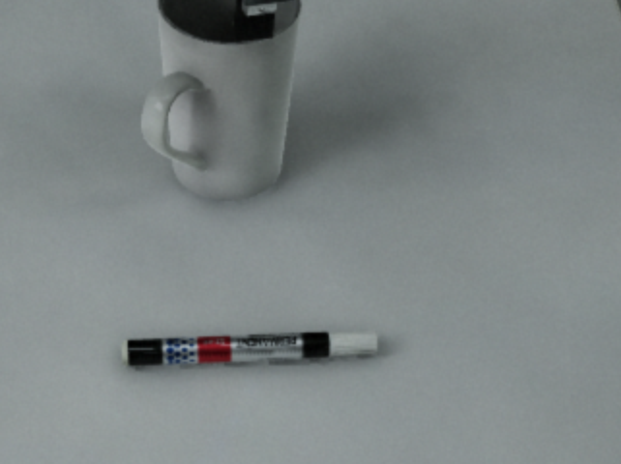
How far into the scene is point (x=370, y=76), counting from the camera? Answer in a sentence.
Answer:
The distance between the lens and point (x=370, y=76) is 41.6 inches.
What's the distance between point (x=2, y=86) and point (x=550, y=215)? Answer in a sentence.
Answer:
The actual distance between point (x=2, y=86) and point (x=550, y=215) is close to 14.9 inches.
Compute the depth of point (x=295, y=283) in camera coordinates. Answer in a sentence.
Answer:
Point (x=295, y=283) lies at roughly 35.7 inches from the camera.
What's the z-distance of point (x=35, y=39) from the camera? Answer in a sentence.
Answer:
Point (x=35, y=39) is at a depth of 42.1 inches.
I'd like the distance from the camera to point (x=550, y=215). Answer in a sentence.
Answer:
The photo places point (x=550, y=215) at a depth of 37.9 inches.
